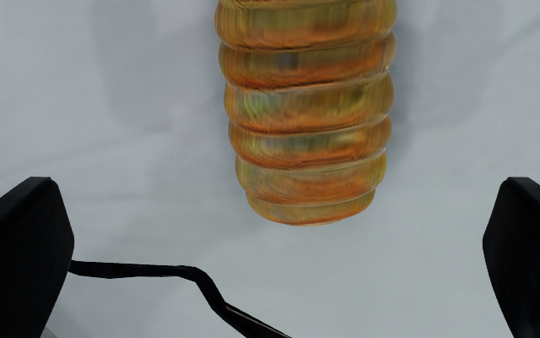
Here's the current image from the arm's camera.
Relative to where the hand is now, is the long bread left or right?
right
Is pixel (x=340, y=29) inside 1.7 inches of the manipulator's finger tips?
no
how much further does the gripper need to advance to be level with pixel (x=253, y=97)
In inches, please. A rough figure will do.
around 3 inches
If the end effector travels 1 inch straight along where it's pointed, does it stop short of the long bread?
yes
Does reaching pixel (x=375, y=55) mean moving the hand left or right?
right
